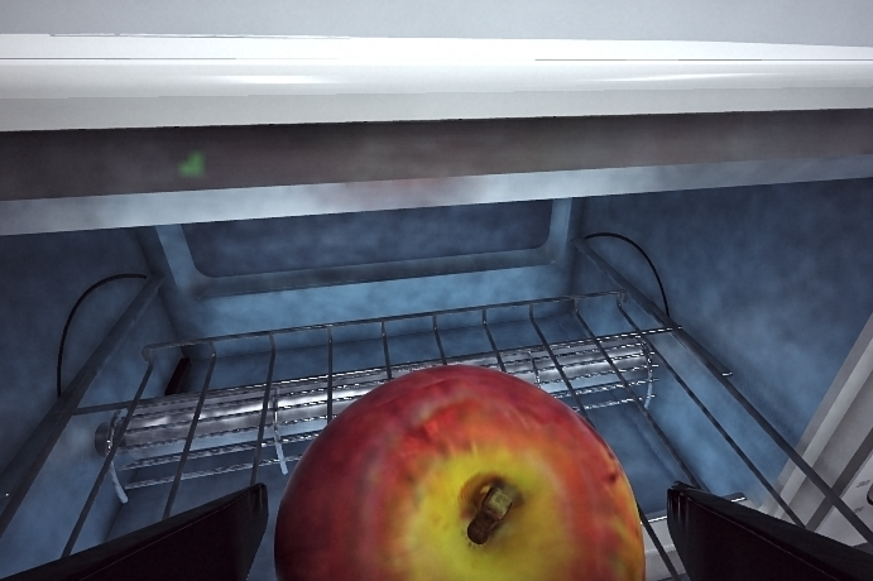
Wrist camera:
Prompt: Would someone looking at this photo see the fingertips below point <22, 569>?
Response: no

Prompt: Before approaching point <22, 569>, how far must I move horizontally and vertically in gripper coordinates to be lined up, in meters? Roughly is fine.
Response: left 0.14, down 0.04

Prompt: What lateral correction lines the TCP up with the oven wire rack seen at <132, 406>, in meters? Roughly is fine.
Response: left 0.12

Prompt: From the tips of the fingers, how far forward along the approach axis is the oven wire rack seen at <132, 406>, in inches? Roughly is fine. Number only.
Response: 2

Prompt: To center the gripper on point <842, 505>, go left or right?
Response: right

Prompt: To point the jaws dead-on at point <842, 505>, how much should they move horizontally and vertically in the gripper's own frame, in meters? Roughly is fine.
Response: right 0.12, down 0.02

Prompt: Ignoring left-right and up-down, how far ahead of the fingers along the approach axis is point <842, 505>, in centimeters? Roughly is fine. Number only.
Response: 4

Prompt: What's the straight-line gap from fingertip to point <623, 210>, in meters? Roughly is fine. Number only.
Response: 0.20

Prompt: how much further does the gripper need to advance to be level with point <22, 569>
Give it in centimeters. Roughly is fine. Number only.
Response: 4

